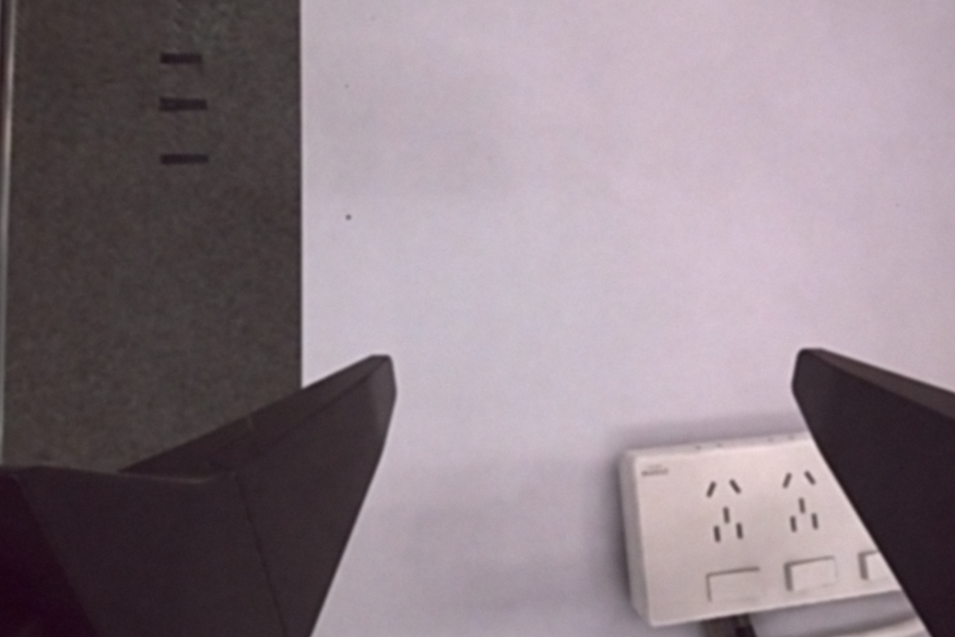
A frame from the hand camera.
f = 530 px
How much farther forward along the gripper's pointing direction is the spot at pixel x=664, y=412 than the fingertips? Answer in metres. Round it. 0.16 metres
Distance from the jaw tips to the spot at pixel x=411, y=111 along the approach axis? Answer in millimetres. 226 millimetres
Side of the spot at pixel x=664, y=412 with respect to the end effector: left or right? Right
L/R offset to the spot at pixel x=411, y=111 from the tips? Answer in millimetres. 87 millimetres left
